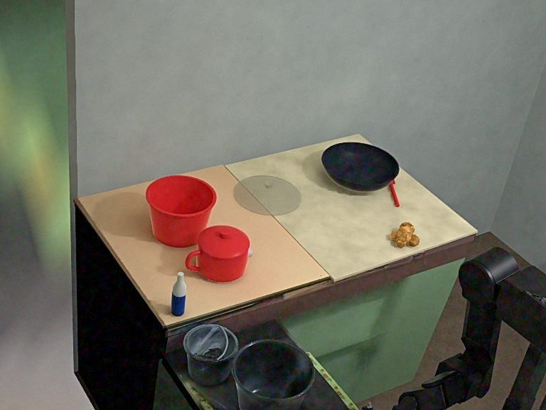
| range to the black container at pixel (260, 386) (meters) | 2.53 |
| dist the glass lid at pixel (255, 188) to the black pan at pixel (348, 169) (meters) | 0.44 |
| closest to lens, the translucent grey bucket at pixel (213, 332) or the red bucket at pixel (185, 211) | translucent grey bucket |
| the red lidded container at pixel (222, 248) distance to camera (meters) | 2.69 |
| distance camera to the ginger at pixel (405, 232) (meters) | 3.00 |
| distance camera to the glass lid at pixel (255, 188) (meters) | 3.14 |
| Euclidean the black container at pixel (260, 386)–the red bucket at pixel (185, 211) (meters) | 0.74 |
| which nearer the spot at (195, 237) or the black pan at pixel (348, 169) | spot at (195, 237) |
